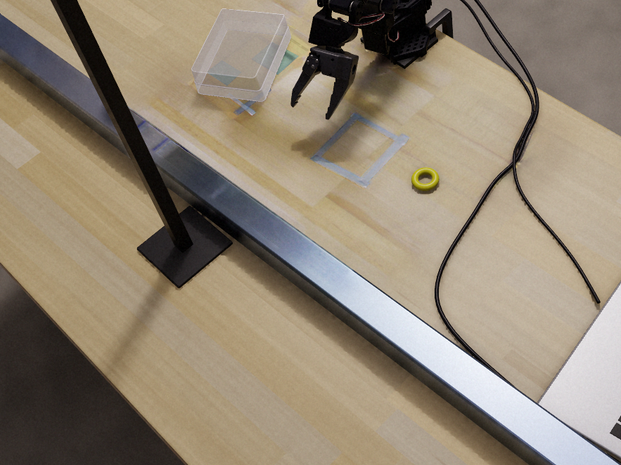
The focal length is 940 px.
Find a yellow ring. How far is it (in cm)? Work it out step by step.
Pixel: (431, 184)
Endpoints: (411, 179), (439, 179)
Size in the image = 439 - 411 = 28 px
True size ≈ 4.0 cm
Depth = focal length * true size / size in the image = 940 * 4.0 / 28 = 134.3 cm
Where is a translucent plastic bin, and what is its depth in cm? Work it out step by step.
Pixel: (257, 55)
Endpoints: (206, 39), (278, 69)
Size in the image = sqrt((278 - 206)^2 + (69 - 39)^2) = 78 px
True size ≈ 12.4 cm
Depth = focal length * true size / size in the image = 940 * 12.4 / 78 = 149.4 cm
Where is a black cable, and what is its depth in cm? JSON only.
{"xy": [457, 237], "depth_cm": 128.0}
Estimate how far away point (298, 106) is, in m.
1.47
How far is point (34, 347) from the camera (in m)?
2.22
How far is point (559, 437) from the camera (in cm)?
105.3
